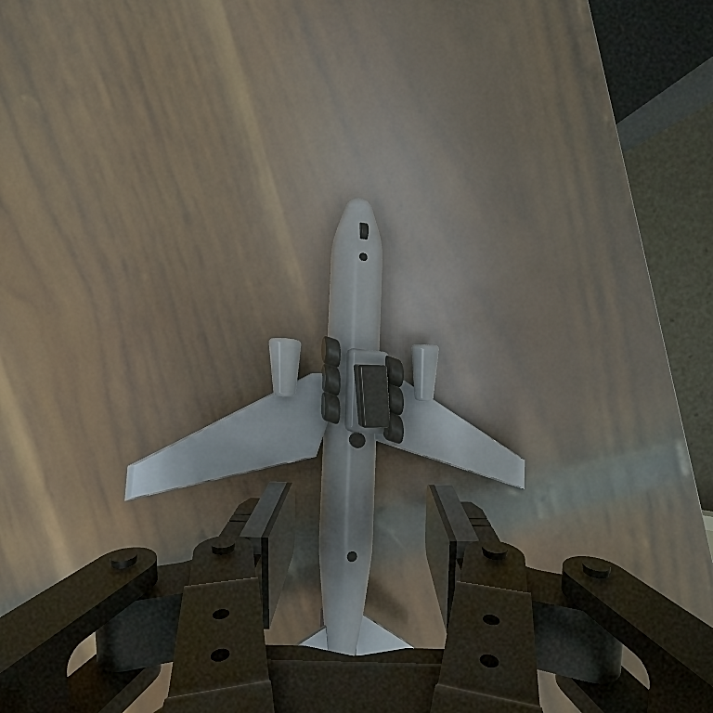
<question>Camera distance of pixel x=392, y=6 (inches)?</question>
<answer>6.3 inches.</answer>
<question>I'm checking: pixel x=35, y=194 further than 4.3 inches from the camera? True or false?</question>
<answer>True.</answer>
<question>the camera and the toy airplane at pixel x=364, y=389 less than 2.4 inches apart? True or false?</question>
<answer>False.</answer>
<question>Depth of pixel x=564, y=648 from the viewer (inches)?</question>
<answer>3.8 inches.</answer>
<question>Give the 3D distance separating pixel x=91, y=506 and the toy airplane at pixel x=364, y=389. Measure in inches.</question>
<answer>4.4 inches.</answer>
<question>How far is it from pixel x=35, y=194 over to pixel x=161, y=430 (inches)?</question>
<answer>3.4 inches.</answer>
